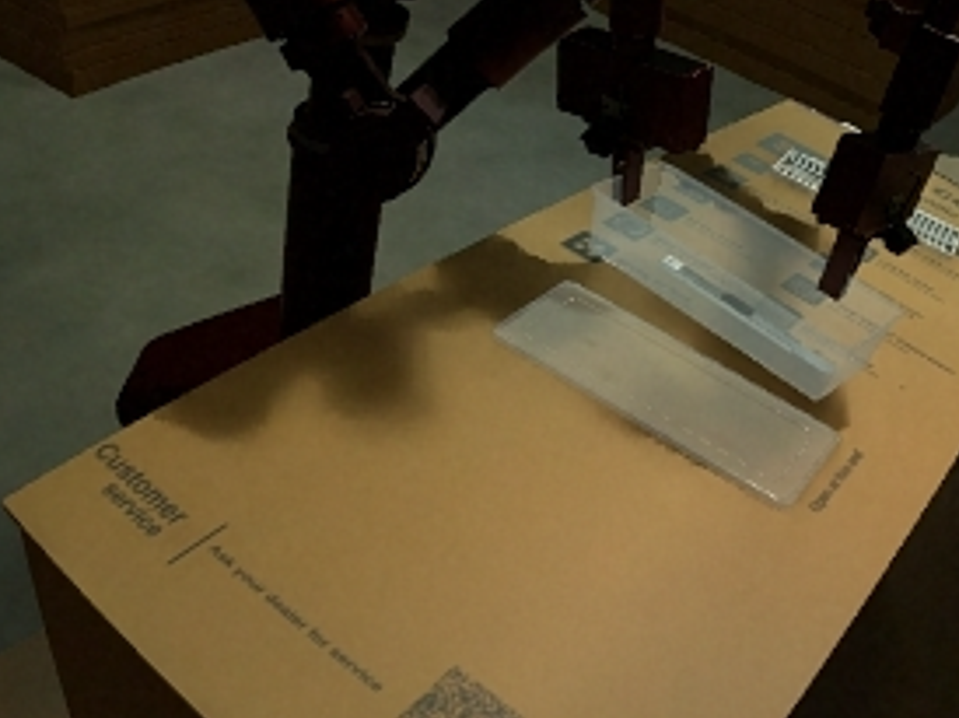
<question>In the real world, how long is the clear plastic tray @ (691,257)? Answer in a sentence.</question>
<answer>It's 292 millimetres long.</answer>
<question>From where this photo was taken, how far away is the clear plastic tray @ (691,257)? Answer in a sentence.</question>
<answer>That's 887 millimetres.</answer>
